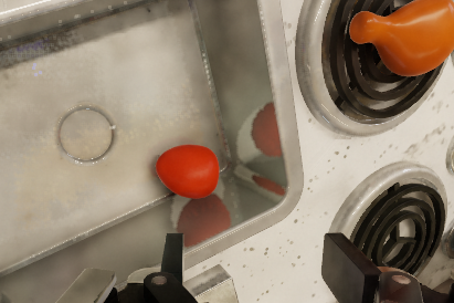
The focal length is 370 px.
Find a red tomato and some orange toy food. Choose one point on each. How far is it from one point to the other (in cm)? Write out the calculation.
Red tomato: at (172, 168), depth ≈ 27.5 cm
Orange toy food: at (421, 48), depth ≈ 21.8 cm
Difference across the image ≈ 16.1 cm
Depth difference = 27.5 - 21.8 = 5.7 cm
Straight-line distance = √(difference across the image² + depth difference²) = √(16.1² + 5.7²) = 17.1 cm
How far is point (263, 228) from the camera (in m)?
0.271
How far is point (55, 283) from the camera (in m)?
0.253
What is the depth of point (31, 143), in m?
0.256
